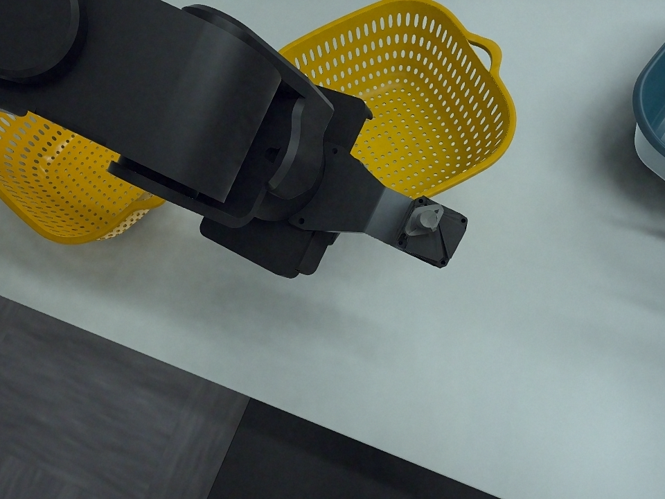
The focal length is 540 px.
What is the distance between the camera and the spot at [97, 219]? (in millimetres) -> Approximately 547 mm
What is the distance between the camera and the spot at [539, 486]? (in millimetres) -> Approximately 459 mm
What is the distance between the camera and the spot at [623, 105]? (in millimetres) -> Approximately 563 mm
